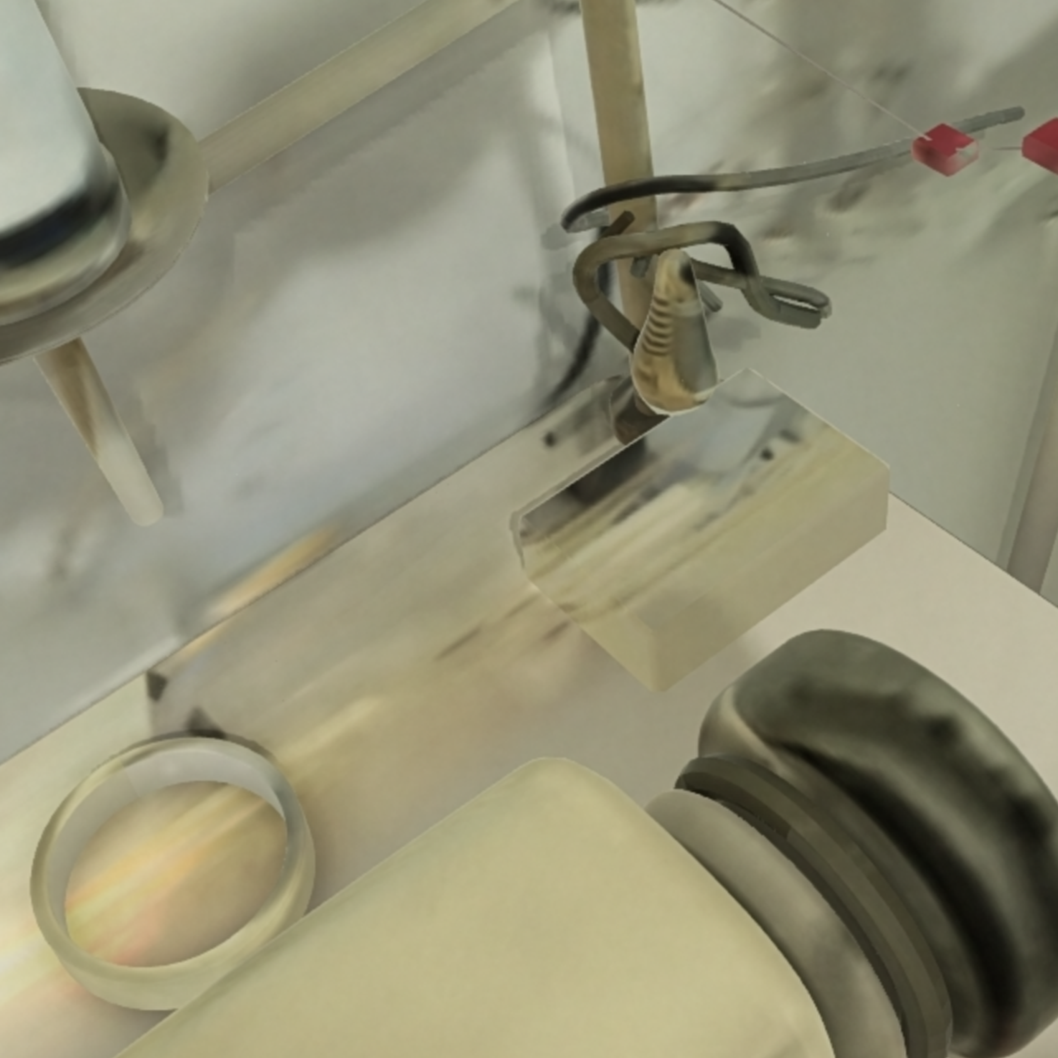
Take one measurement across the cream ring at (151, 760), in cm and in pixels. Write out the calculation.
Actual size ≈ 9.3 cm
Edge pixels: (52, 951), (287, 779)
Apparent size = sqrt((287 - 52)^2 + (951 - 779)^2) = 291 px
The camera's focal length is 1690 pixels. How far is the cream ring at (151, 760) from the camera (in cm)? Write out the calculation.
Distance from the camera = focal length * actual size / apparent size = 1690 * 9.3 / 291 = 54.0 cm
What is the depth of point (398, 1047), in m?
0.30
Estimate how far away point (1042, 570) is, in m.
1.08
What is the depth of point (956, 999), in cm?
34.1
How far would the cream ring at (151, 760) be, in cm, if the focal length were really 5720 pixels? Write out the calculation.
Distance from the camera = focal length * actual size / apparent size = 5720 * 9.3 / 291 = 182.8 cm
